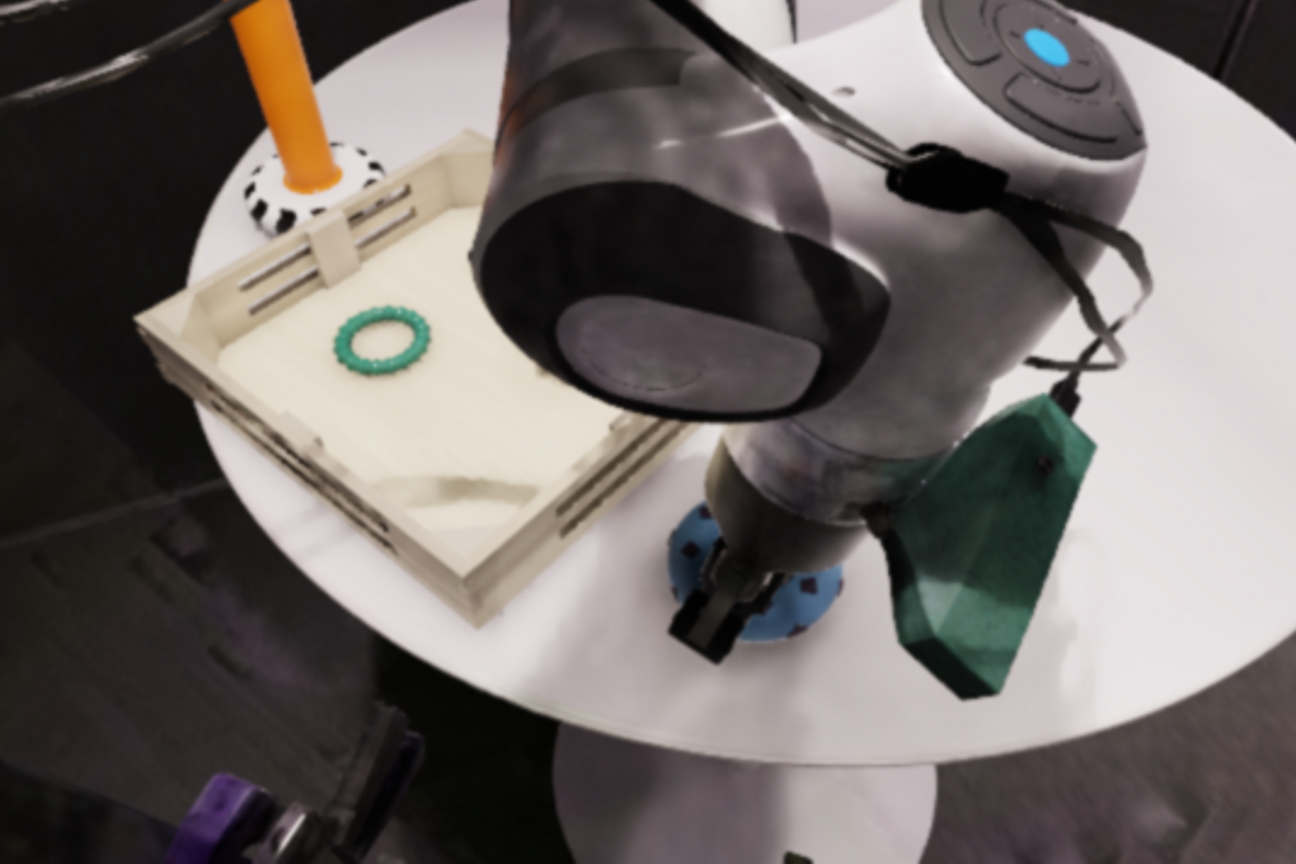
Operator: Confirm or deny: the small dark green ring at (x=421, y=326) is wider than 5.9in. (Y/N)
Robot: N
